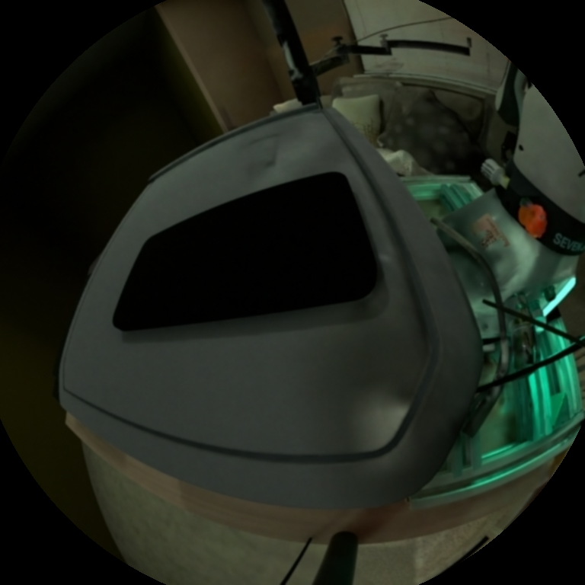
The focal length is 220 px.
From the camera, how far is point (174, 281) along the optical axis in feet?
0.344

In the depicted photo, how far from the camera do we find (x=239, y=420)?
0.068m

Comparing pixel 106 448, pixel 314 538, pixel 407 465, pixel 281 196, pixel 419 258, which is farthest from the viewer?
pixel 106 448

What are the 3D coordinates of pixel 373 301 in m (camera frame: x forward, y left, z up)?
(0.077, -0.030, -0.003)

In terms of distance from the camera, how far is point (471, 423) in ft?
0.424

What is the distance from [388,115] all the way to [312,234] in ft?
4.865

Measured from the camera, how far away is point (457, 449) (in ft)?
0.432

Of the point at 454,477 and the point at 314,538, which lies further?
the point at 314,538

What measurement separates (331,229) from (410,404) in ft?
0.235

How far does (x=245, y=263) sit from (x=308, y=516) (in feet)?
0.942

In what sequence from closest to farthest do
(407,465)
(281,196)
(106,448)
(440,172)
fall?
(407,465) → (281,196) → (106,448) → (440,172)

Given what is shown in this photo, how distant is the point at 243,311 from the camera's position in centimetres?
8.4

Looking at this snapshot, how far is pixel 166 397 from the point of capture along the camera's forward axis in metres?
0.082

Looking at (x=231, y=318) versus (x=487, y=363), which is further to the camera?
(x=487, y=363)

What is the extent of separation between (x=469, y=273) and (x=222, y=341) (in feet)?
0.665

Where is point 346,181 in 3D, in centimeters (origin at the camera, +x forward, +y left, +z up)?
(10.3, -2.8, 5.8)

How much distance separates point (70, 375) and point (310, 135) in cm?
33.5

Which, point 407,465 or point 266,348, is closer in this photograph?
point 407,465

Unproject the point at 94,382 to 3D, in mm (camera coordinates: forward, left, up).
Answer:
(104, 144, -66)

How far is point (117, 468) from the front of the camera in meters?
0.240

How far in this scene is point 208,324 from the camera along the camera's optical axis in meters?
0.096

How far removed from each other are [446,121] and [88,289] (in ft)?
4.501

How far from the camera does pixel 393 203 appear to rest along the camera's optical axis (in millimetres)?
98
